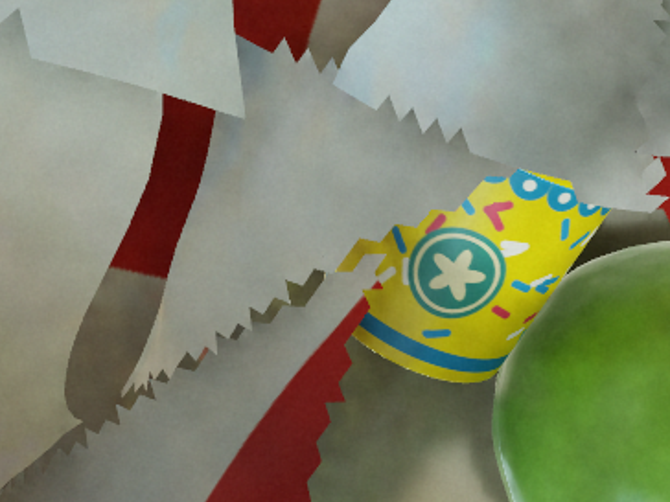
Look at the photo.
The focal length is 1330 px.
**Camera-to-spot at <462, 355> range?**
0.232 m, roughly.

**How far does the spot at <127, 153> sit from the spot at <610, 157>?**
About 0.057 m, straight-line.

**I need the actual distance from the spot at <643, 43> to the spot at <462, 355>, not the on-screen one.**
Just about 0.101 m.

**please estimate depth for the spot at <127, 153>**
It's roughly 0.130 m from the lens.

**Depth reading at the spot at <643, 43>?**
Depth: 0.140 m.

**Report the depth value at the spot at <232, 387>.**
0.185 m.

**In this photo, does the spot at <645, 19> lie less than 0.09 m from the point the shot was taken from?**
nope

